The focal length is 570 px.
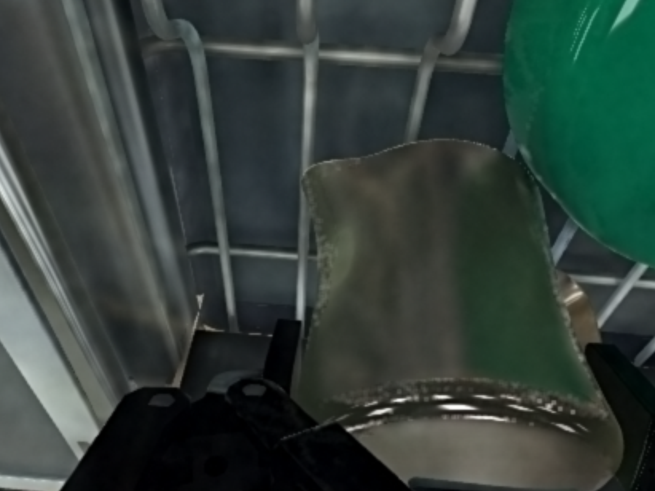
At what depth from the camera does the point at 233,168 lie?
0.211 metres

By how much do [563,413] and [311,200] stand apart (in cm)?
9.0

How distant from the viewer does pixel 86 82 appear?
12.9cm

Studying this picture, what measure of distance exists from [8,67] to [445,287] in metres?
0.095

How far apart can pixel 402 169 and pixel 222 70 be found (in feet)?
0.226

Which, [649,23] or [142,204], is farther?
[142,204]

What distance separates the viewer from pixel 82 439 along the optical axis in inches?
7.54

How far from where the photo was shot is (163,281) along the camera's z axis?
0.633 ft

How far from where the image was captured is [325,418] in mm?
117

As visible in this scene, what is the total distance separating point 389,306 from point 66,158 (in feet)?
0.253

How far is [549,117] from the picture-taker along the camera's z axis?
13.4cm

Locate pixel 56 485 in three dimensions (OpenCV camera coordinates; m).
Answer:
(-0.115, 0.101, 0.230)

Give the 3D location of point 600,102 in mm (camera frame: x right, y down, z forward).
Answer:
(58, -30, 128)

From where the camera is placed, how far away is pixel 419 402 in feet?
0.355

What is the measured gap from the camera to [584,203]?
6.13 inches

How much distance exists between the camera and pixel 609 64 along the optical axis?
0.393ft

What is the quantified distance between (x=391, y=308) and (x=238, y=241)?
0.123 m

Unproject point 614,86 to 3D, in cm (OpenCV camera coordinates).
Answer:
(5.9, -3.2, 12.4)

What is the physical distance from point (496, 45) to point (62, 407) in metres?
0.171
